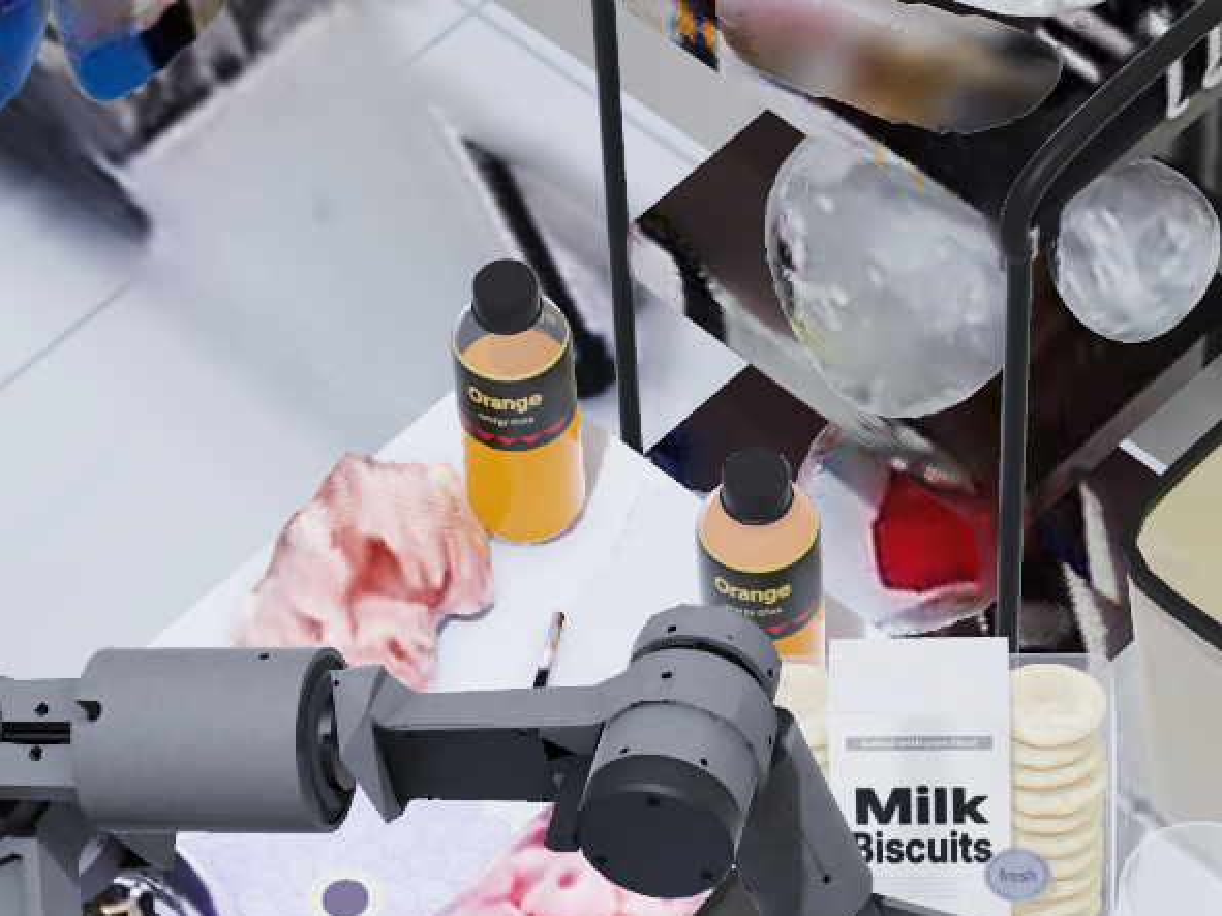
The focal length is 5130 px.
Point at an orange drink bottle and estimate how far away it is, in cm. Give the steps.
Location: (517, 431)
Edge pixels: (459, 426), (578, 415)
Size in pixels = sqrt((578 - 459)^2 + (426 - 415)^2) = 120 px
True size: about 5.6 cm
Distance from the camera = focal length * true size / size in pixels = 5130 * 5.6 / 120 = 239.4 cm
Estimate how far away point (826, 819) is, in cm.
196.2
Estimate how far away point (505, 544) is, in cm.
246.4
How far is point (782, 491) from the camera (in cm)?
226.3
